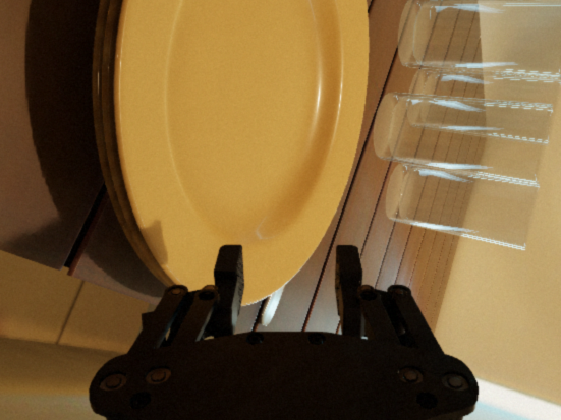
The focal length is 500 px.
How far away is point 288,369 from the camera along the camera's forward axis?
0.122m

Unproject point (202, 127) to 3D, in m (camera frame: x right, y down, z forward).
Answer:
(-0.037, -0.039, 0.240)

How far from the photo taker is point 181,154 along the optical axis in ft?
0.757

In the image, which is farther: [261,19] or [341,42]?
[341,42]

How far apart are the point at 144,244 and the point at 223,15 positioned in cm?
11.4

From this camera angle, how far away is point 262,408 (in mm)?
112

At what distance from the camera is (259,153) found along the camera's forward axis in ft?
0.940

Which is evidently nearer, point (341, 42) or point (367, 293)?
point (367, 293)

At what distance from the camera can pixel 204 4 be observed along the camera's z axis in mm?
225

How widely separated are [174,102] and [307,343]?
13.2 centimetres

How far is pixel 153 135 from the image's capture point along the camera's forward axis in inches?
7.58

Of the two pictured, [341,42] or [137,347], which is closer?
[137,347]

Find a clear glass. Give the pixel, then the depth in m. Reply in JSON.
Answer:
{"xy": [411, 127], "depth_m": 0.463}

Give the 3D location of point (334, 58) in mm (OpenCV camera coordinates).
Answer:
(35, -99, 327)

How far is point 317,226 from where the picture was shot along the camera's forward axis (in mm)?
335

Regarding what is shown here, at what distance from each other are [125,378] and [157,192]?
0.298 feet

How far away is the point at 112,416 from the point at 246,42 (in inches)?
7.66

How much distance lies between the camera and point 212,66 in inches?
9.33
